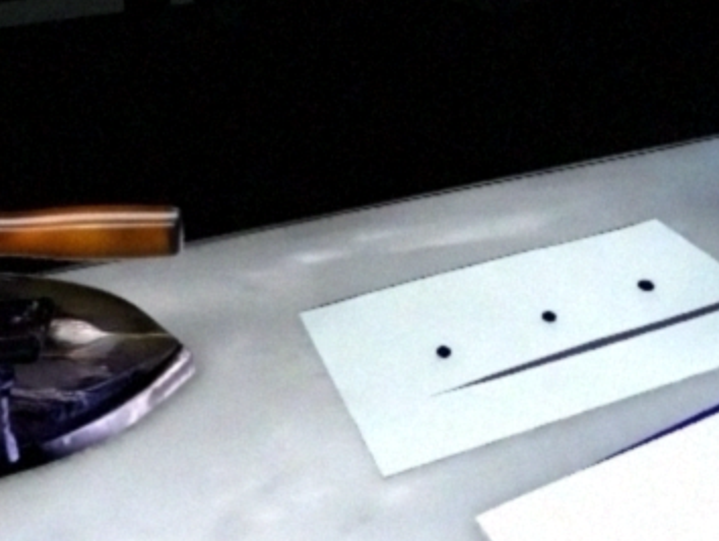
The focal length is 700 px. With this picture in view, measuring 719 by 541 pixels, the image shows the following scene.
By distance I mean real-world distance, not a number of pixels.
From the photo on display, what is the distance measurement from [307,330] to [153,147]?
57.2 centimetres

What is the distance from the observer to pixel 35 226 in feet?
1.169

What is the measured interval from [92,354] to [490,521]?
232 mm

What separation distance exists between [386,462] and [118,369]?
0.520ft

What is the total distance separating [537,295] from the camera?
50.3 cm

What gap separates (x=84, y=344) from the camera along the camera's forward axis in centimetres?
41.1

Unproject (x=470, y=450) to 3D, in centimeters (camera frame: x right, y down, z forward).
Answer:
(5.7, 9.5, 40.3)

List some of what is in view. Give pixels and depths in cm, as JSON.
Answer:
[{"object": "white fabric sheet", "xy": [606, 346], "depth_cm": 46.4}, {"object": "iron", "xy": [25, 373], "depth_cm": 38.8}]

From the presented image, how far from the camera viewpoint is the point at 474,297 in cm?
50.1

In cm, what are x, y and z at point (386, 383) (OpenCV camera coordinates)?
(1.4, 6.6, 43.8)

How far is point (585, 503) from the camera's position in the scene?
37.0 cm

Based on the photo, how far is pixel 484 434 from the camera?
409mm

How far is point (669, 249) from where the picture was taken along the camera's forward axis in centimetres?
54.6

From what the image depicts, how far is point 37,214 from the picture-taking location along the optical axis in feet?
1.181
